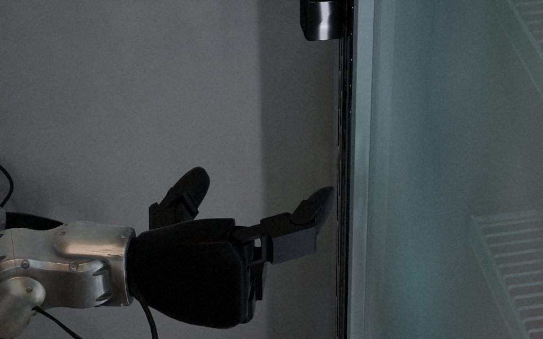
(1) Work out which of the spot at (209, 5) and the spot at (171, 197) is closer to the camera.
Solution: the spot at (171, 197)
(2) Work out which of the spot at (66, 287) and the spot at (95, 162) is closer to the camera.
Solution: the spot at (66, 287)
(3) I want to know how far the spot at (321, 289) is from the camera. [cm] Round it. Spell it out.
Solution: one hundred eighty-two centimetres
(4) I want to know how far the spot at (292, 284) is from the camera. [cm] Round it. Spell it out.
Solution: one hundred eighty-one centimetres
